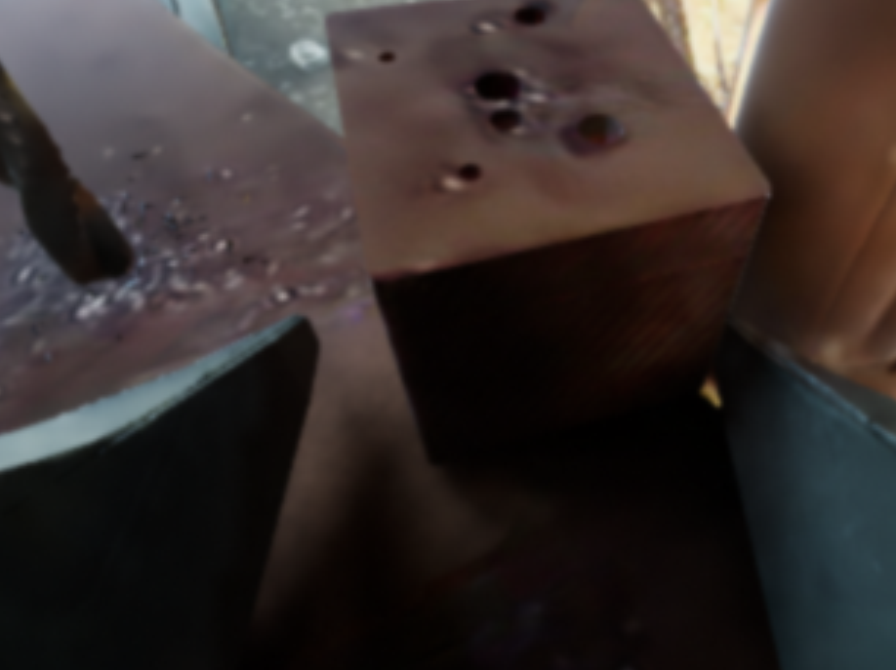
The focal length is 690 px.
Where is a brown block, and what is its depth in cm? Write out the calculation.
Location: (551, 285)
Edge pixels: (363, 242), (764, 175)
Span in pixels = sqrt((764 - 363)^2 + (242 - 175)^2) = 407 px
Actual span ≈ 6.5 cm
Depth = focal length * actual span / span in pixels = 690 * 6.5 / 407 = 11.0 cm
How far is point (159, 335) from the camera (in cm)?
16.2
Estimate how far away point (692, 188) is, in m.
0.110
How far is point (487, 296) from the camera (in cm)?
10.7
